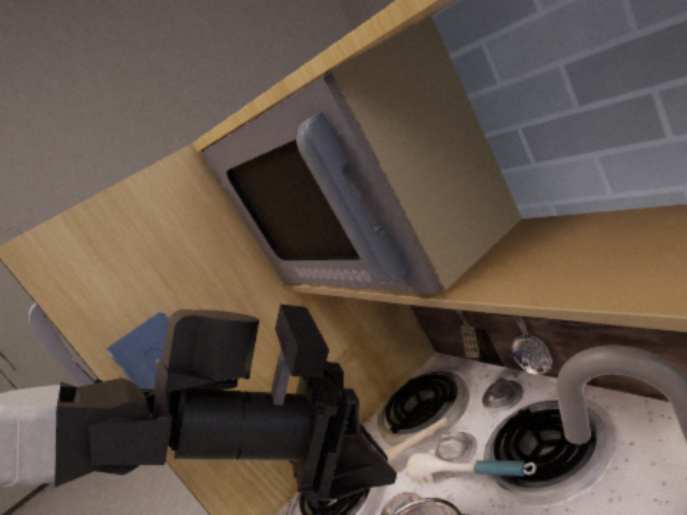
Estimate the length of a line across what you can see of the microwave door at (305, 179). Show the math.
Physical span ≈ 19.0 cm
Edge pixels: (266, 113), (371, 288)
Span in the image = √((371 - 266)² + (288 - 113)²) = 204 px
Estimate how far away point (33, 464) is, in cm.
35.9
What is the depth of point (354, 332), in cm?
75.8
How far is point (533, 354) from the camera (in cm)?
63.4
